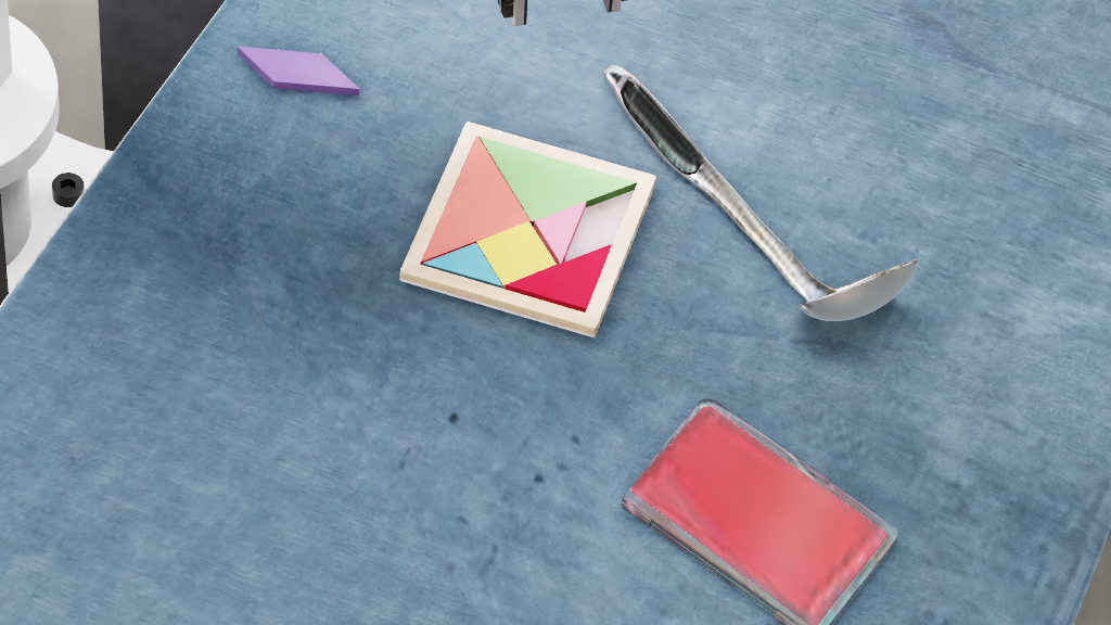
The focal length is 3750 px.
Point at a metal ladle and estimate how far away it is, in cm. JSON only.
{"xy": [648, 109], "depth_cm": 218.6}
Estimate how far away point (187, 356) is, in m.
2.067
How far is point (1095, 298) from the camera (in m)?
2.133
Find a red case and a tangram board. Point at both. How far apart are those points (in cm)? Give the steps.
Red case: pixel (841, 545), depth ≈ 200.8 cm
Tangram board: pixel (612, 215), depth ≈ 214.4 cm
Offset in the image plane ≈ 21.6 cm
Depth offset = 214.4 - 200.8 = 13.6 cm
Distance = √(offset in the image plane² + depth offset²) = √(21.6² + 13.6²) = 25.5 cm
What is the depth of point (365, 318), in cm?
209.1
